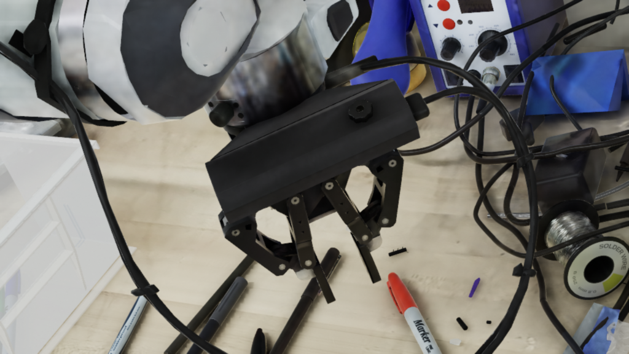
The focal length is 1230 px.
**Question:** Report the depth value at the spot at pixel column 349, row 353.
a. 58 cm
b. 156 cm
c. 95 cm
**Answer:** c.

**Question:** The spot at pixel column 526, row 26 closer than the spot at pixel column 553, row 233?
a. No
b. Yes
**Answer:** a.

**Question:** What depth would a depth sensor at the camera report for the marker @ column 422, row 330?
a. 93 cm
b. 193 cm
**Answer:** a.

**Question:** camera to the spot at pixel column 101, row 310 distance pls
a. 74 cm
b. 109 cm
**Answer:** b.

